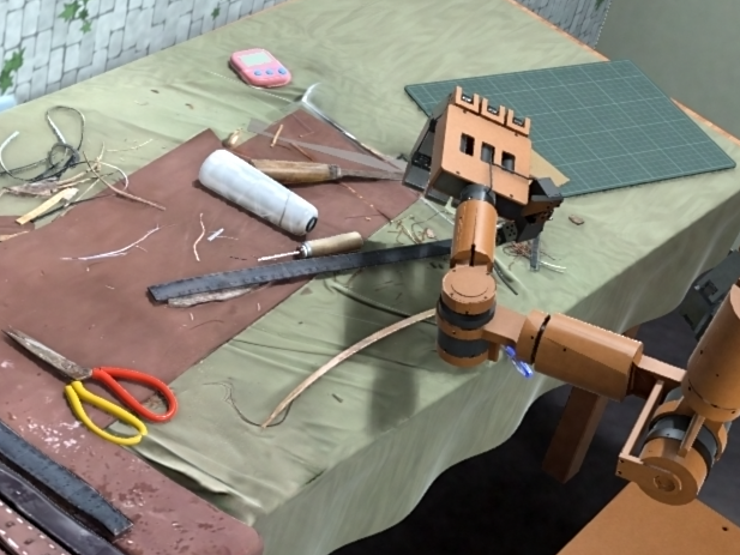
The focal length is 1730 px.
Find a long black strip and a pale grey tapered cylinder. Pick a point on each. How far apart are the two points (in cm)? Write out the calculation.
Long black strip: pixel (227, 277), depth ~ 214.9 cm
Pale grey tapered cylinder: pixel (295, 219), depth ~ 224.1 cm
Gap in the image plane ~ 10.8 cm
Depth gap = 224.1 - 214.9 = 9.2 cm
Straight-line distance = sqrt(gap in the image plane**2 + depth gap**2) = sqrt(10.8**2 + 9.2**2) = 14.2 cm
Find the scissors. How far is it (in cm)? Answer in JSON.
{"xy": [74, 392], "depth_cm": 193.3}
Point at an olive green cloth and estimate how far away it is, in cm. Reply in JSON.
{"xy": [325, 35], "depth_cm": 266.0}
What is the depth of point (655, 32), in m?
3.80
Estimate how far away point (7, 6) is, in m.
2.21
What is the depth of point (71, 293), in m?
2.06
